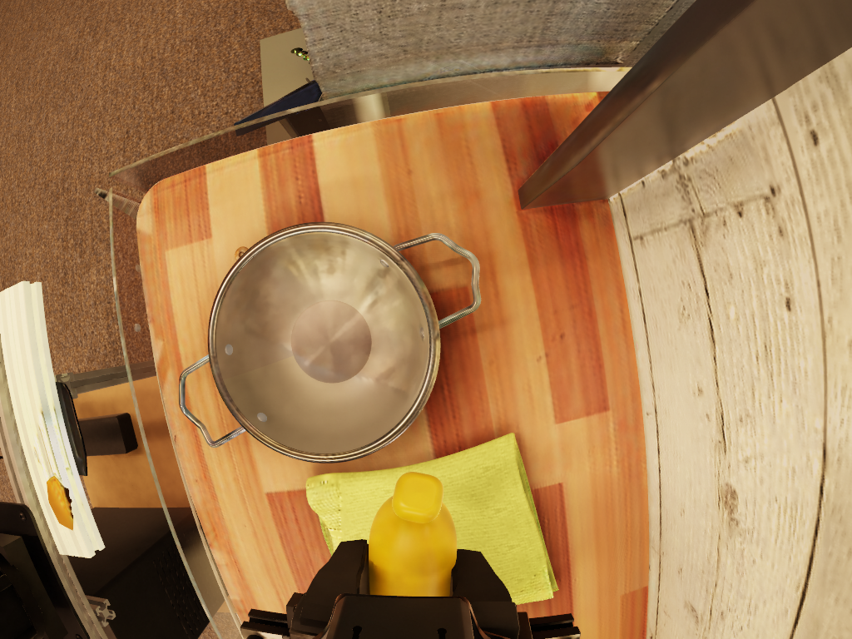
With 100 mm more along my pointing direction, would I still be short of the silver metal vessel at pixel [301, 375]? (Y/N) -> N
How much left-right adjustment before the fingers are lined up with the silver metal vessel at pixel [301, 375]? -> I'd say 5.3 cm to the left.
